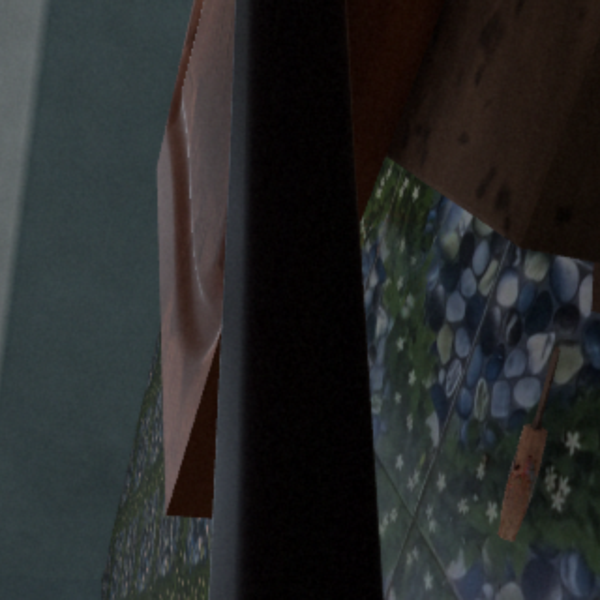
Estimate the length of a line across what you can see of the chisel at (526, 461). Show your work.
Real size ~ 19.5 cm
Opposite edges: (507, 539), (555, 347)
Size in pixels = sqrt((555 - 507)**2 + (539 - 347)**2) = 198 px
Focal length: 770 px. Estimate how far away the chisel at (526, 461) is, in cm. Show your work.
Depth = focal length * real size / size in pixels = 770 * 19.5 / 198 = 75.8 cm
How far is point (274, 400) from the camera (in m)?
0.081
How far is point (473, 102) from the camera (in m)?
0.110
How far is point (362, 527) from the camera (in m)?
0.078
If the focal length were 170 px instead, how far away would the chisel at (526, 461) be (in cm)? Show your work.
Depth = focal length * real size / size in pixels = 170 * 19.5 / 198 = 16.7 cm
